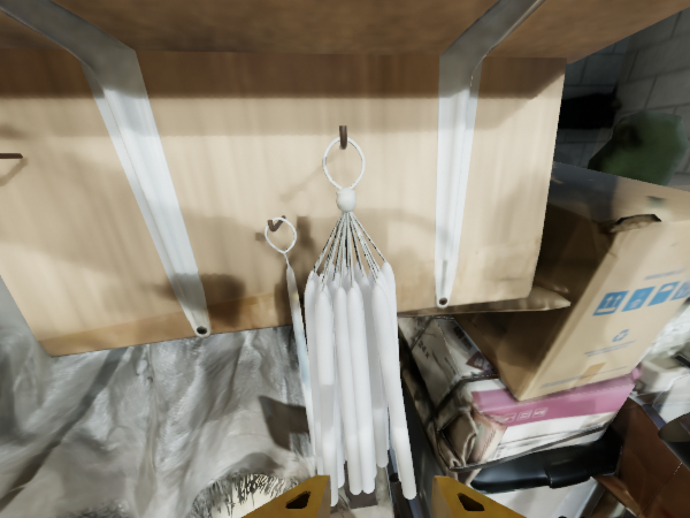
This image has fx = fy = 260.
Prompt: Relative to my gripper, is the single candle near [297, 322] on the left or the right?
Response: Left.

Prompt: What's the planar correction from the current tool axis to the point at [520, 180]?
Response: Right: 11.5 cm, up: 10.5 cm.

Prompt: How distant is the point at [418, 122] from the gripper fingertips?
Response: 19.7 cm.

